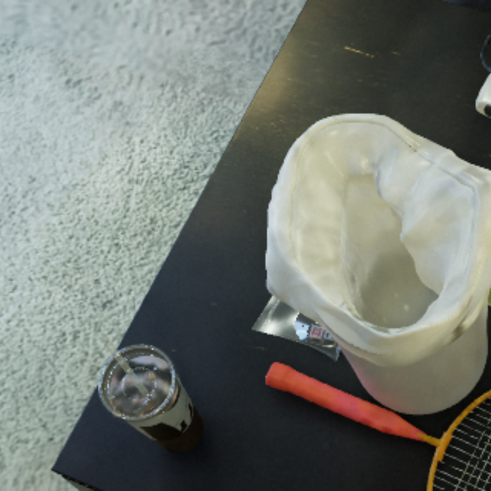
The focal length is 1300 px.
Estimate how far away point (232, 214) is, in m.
1.71
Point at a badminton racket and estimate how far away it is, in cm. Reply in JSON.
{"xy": [347, 402], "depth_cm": 153.1}
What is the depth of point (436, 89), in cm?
174.4
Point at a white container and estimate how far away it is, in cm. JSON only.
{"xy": [387, 194], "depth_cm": 131.3}
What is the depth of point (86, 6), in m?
2.43
